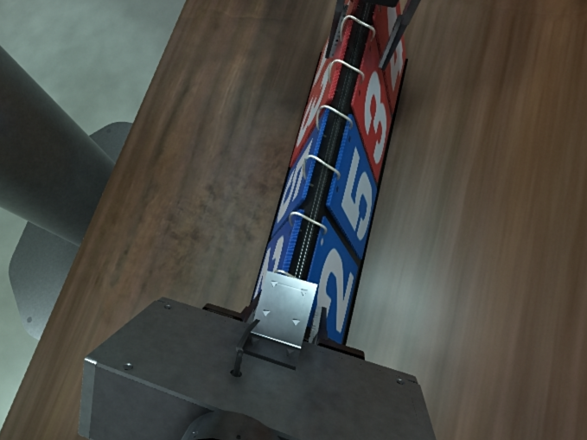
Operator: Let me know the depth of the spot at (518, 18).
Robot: 53.1 cm
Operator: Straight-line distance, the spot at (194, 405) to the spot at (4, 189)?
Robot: 41.2 cm
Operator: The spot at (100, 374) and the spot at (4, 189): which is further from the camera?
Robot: The spot at (4, 189)
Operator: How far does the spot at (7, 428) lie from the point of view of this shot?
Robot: 37.7 cm
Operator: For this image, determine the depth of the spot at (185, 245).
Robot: 44.7 cm
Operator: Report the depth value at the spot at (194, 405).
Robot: 14.6 cm
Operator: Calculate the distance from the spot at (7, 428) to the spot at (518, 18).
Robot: 76.1 cm
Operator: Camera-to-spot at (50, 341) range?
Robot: 41.0 cm
